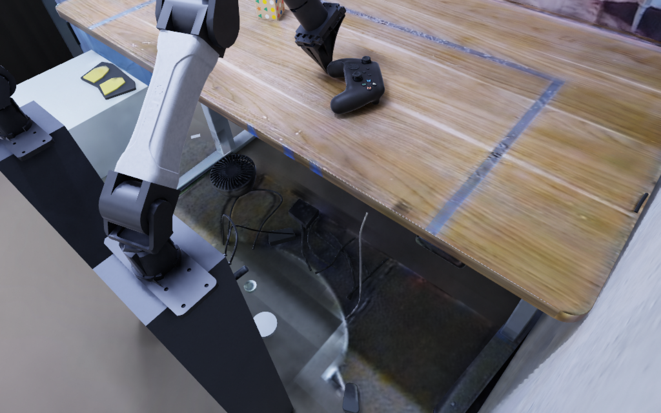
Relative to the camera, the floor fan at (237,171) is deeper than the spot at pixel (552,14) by 31.9 inches.
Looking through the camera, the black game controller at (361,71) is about 32.6 inches away.
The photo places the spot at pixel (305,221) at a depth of 67.6 inches.
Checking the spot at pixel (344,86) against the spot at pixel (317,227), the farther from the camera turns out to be the spot at pixel (317,227).
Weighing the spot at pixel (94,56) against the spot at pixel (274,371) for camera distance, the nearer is the spot at pixel (274,371).
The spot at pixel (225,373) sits 31.9 inches from the camera.
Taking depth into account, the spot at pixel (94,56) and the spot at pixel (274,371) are 75.4 inches apart.
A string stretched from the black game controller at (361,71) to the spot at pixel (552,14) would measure 22.0 inches.
